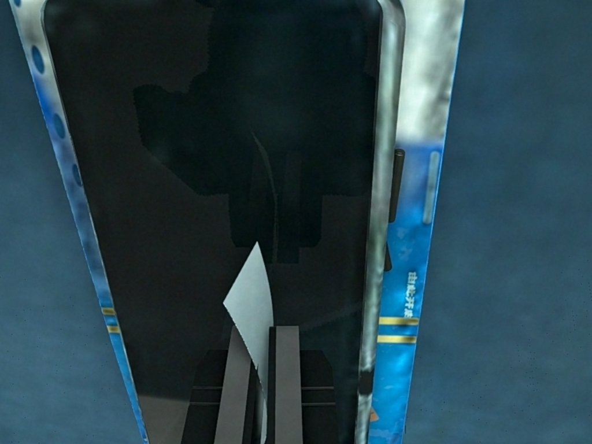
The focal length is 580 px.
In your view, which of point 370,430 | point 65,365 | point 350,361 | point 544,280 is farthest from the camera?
point 65,365

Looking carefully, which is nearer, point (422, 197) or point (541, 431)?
point (422, 197)

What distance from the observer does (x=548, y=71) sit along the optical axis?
7.01 inches

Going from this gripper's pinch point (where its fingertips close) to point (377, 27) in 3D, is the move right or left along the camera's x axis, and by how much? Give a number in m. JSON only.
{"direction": "right", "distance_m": 0.023}

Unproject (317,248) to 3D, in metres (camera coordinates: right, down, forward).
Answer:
(0.005, 0.007, 0.149)

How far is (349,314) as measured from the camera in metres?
0.162

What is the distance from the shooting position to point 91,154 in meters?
0.134

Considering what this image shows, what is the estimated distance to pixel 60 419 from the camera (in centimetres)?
27.1

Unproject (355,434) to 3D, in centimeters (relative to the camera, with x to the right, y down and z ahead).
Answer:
(2.0, 7.0, 19.2)

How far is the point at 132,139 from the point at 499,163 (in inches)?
4.85

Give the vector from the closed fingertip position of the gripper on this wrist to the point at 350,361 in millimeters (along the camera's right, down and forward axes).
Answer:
(23, 6, 40)

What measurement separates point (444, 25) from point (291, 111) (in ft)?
0.124

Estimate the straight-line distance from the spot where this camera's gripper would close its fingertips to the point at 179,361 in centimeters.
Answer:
4.9

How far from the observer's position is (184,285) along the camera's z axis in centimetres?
15.7

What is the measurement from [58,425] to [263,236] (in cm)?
18.7

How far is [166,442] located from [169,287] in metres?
0.069

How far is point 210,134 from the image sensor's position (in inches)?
5.17

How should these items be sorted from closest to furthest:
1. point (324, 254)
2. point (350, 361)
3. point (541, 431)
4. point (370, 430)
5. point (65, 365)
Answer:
point (324, 254) < point (350, 361) < point (370, 430) < point (65, 365) < point (541, 431)

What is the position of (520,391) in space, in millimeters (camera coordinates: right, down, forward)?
(100, 76, 260)

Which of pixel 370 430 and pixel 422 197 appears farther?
pixel 370 430

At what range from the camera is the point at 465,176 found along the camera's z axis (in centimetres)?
19.8

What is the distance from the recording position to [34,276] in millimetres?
223

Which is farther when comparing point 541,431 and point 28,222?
point 541,431

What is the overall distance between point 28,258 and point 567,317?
0.211 meters

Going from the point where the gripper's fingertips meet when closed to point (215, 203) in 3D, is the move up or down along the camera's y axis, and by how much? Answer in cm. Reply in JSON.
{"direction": "up", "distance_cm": 3.9}

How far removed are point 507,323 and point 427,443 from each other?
3.23 inches

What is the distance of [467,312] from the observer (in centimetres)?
23.3
